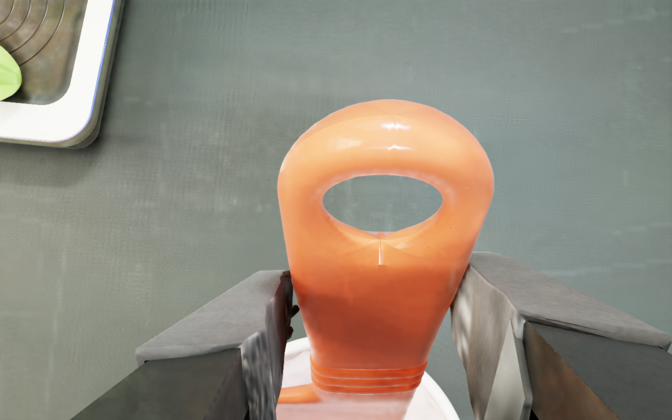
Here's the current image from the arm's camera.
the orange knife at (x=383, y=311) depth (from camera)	10 cm
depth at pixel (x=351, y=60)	39 cm
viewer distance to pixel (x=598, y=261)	36 cm
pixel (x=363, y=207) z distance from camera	37 cm
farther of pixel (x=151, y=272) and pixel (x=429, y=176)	pixel (x=151, y=272)
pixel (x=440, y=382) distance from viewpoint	35 cm
